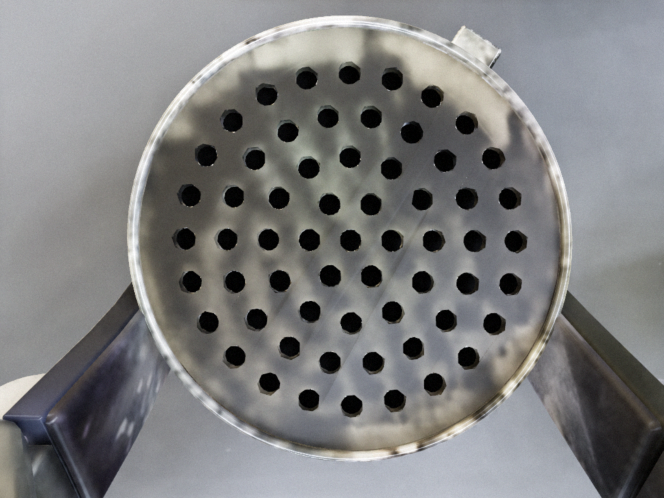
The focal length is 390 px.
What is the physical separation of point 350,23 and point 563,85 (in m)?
0.122

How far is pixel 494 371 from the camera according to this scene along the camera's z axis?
0.081 m

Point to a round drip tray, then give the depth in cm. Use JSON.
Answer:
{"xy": [275, 268], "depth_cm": 8.0}

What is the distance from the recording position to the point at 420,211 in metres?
0.080

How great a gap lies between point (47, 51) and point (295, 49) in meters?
0.136

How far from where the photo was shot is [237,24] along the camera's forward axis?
0.513 ft

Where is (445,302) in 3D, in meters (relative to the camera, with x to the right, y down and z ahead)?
(0.024, 0.011, 0.080)

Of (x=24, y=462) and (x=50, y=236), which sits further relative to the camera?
(x=50, y=236)

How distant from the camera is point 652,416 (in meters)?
0.057

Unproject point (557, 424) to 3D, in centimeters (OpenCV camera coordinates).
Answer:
(4.6, 3.5, 7.8)

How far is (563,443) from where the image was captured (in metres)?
0.156

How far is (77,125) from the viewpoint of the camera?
15.5cm

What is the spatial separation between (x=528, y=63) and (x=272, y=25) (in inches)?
4.14

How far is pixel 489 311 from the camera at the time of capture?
0.080 m

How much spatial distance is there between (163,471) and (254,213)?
0.433ft

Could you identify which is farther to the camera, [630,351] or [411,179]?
[630,351]

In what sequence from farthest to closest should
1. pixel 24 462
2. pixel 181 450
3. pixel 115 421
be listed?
pixel 181 450
pixel 115 421
pixel 24 462

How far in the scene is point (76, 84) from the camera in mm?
155
